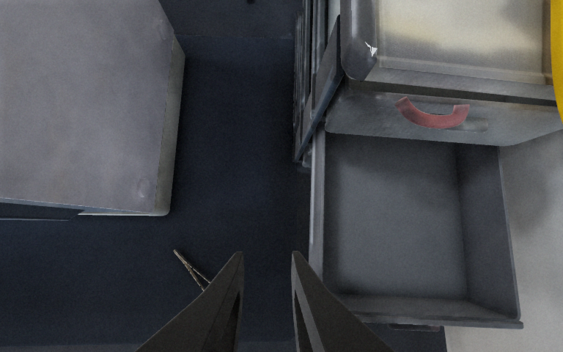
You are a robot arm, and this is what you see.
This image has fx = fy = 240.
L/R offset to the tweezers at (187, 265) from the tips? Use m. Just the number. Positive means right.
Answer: -0.075
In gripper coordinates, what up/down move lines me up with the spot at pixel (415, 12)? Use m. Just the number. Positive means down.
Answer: -0.097
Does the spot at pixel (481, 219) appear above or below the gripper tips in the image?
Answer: above
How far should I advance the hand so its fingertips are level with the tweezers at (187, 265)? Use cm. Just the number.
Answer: 8.6
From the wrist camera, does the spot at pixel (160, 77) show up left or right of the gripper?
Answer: left
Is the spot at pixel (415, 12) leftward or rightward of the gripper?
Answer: right
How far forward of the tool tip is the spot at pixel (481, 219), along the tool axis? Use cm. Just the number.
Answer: 5.2
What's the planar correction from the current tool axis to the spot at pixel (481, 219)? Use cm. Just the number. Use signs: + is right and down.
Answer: [14.3, 1.8]
